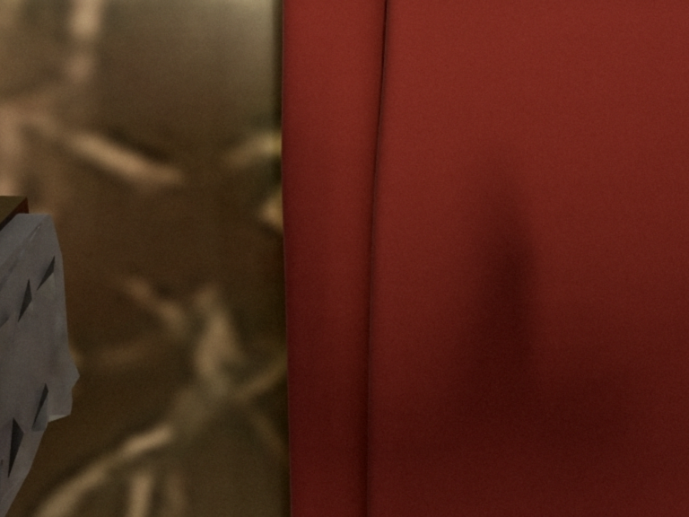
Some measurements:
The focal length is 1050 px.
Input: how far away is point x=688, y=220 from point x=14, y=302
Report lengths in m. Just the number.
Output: 0.102
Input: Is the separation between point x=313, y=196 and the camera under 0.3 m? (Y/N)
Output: Y
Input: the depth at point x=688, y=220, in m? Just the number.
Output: 0.140
